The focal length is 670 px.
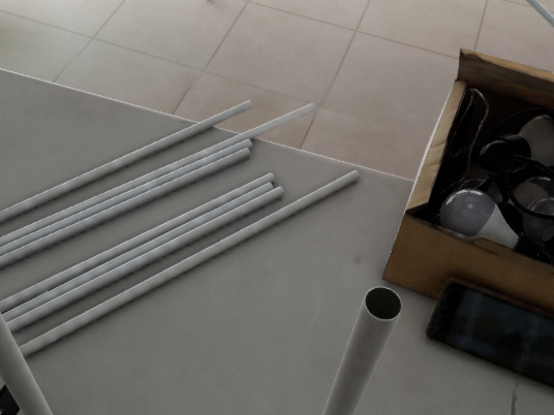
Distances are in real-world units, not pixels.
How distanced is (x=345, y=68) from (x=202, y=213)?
135.2cm

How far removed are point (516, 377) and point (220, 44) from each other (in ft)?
5.188

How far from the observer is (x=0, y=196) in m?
0.835

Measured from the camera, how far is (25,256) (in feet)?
2.572

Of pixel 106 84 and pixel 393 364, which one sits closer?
pixel 393 364

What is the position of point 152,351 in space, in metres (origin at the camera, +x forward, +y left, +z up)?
(0.731, 0.134, -0.155)

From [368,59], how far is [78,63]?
896mm

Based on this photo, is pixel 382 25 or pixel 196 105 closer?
pixel 196 105

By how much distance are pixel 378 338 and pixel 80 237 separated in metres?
0.651

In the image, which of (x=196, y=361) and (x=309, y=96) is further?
(x=309, y=96)

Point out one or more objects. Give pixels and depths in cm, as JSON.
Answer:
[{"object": "black smartphone", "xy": [523, 353], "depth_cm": 73.5}]

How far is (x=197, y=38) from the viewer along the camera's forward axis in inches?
83.07

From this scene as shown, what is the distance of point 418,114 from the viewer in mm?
1980

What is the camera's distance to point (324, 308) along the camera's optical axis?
0.779m

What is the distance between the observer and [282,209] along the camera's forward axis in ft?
2.769

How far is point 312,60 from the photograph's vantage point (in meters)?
2.087

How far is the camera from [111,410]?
0.691 metres

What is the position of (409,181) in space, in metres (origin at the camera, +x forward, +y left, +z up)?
(0.901, -0.176, 0.035)
